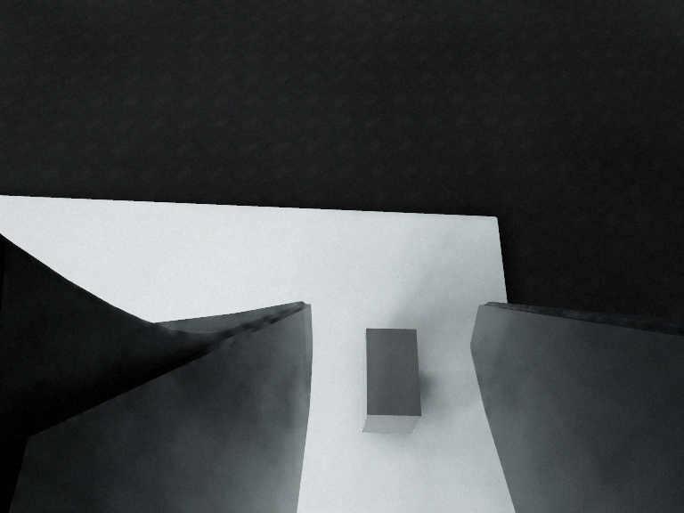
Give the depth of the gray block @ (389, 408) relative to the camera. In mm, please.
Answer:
126 mm
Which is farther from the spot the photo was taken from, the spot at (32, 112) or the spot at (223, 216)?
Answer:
the spot at (32, 112)
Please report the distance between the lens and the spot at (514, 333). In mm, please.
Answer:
80 mm
